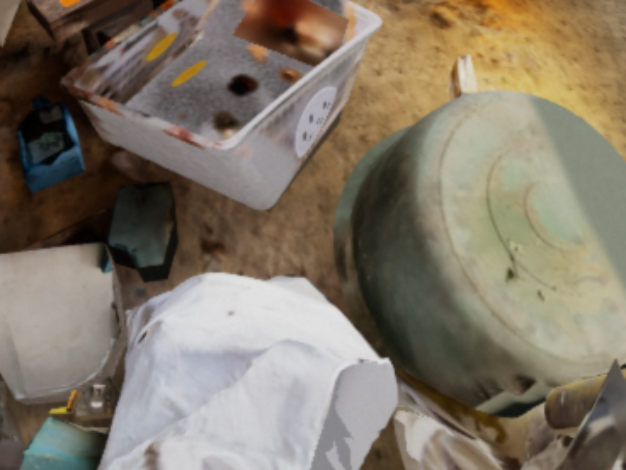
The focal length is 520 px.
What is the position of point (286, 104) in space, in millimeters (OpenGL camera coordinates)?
(-33, 165, -642)

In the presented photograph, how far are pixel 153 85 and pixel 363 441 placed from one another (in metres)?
0.664

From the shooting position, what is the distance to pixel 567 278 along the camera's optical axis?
0.646 metres

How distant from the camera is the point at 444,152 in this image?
0.680 metres

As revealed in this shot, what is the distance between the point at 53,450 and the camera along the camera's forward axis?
0.519 m

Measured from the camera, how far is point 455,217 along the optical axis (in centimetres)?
64.4

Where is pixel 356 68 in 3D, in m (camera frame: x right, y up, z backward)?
(0.069, 0.271, -0.811)

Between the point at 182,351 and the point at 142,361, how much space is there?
50mm

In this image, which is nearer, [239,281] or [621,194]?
[239,281]

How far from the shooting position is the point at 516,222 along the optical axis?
662 millimetres

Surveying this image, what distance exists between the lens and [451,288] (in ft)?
2.001

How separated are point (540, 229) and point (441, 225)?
154 mm

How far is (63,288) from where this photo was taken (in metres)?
0.691

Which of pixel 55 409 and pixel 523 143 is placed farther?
pixel 523 143

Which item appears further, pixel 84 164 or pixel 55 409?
pixel 84 164

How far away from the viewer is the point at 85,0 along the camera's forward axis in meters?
0.742

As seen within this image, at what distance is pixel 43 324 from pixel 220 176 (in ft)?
1.078
